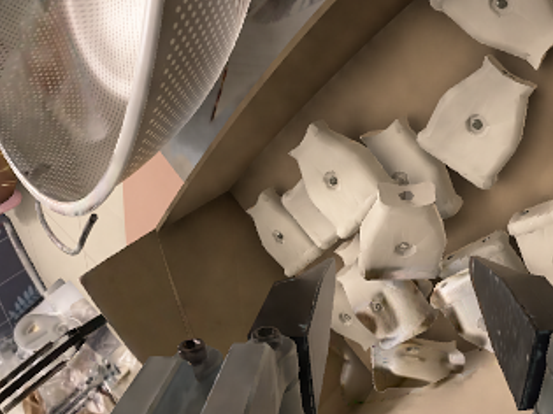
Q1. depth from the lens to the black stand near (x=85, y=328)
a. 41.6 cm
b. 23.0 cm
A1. a

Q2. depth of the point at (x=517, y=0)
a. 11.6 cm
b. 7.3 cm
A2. a

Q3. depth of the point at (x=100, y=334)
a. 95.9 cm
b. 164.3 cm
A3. b

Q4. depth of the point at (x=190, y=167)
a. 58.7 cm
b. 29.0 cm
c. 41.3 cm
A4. b

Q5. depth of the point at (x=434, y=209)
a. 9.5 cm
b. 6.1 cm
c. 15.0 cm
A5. c

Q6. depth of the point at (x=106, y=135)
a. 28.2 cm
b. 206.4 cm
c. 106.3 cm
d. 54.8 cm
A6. a

